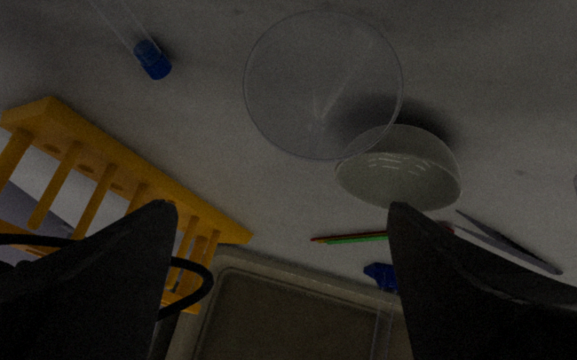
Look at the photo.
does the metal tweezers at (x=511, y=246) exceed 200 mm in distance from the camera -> yes
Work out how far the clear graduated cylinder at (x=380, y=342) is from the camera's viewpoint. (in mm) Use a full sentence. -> The clear graduated cylinder at (x=380, y=342) appears at a camera distance of 414 mm.
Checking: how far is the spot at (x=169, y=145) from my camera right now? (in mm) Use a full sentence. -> The spot at (x=169, y=145) appears at a camera distance of 319 mm.
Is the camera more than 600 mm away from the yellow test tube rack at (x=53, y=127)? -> no
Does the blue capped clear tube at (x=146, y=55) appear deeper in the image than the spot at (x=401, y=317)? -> no
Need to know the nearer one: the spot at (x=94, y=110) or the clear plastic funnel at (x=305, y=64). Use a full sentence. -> In this photo, of the spot at (x=94, y=110) and the clear plastic funnel at (x=305, y=64), the one closer to the camera is the clear plastic funnel at (x=305, y=64).
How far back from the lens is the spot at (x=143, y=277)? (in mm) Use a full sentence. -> The distance between the lens and the spot at (x=143, y=277) is 124 mm.
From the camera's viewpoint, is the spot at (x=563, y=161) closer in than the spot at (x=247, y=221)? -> yes
